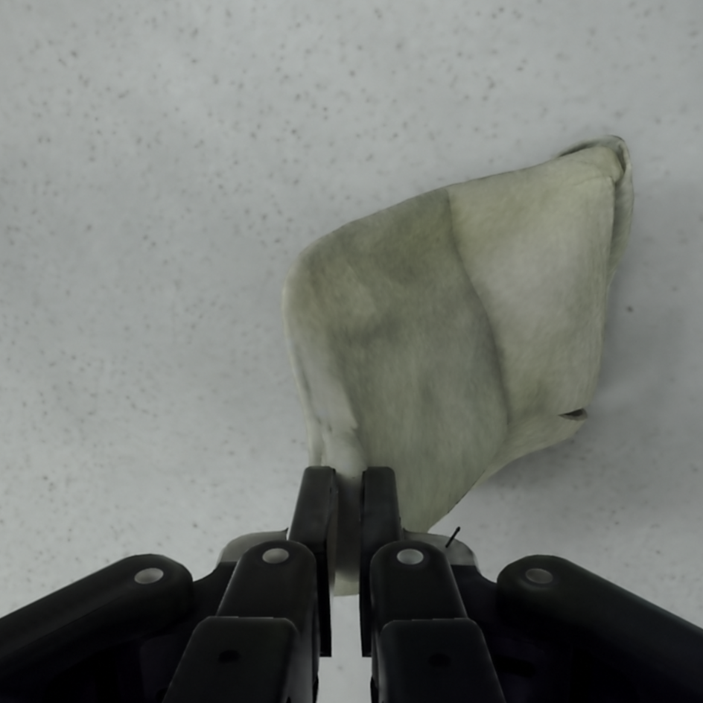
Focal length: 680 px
Measure the surface at (326, 243) to the surface at (395, 606), straight line. Report lengths in inches. Digits only. -> 4.0
Please estimate how far the surface at (302, 286) lies from the surface at (349, 24). Report lengths in inches. Digits only. -> 6.1
Seen from the camera, which is farther off, the surface at (395, 606) or the surface at (349, 24)? -> surface at (349, 24)
Distance of the surface at (442, 237) relative to the surface at (204, 382) in inches? Digits only. -> 5.7
Can you tell me which is farther away, the surface at (442, 237) or the surface at (660, 301)? -> surface at (660, 301)
How far is the surface at (302, 286) from me, looking through this camera in inches? Digits only. -> 6.5
Give the depth of the surface at (204, 382) relative to the camera. Report lengths in inches. Digits only. -> 12.1
